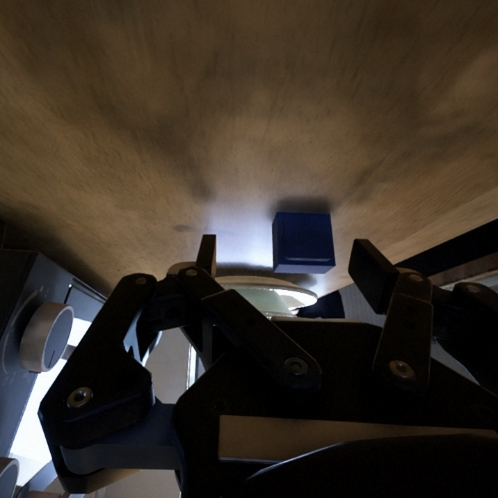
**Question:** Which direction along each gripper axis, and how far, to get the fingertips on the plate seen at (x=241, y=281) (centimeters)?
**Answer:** Left by 1.9cm, down by 8.6cm and forward by 9.5cm

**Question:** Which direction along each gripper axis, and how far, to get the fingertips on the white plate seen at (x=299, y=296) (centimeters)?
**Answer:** Right by 5.4cm, down by 14.5cm and forward by 15.2cm

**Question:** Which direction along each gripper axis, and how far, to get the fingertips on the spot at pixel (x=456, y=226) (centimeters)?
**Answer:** Right by 11.3cm, up by 0.3cm and forward by 2.1cm

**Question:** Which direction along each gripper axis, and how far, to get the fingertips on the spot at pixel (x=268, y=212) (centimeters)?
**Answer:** Left by 0.7cm, up by 1.6cm and forward by 1.2cm

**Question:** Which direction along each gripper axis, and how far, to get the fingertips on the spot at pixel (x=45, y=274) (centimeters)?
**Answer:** Left by 15.2cm, down by 2.9cm and forward by 1.6cm

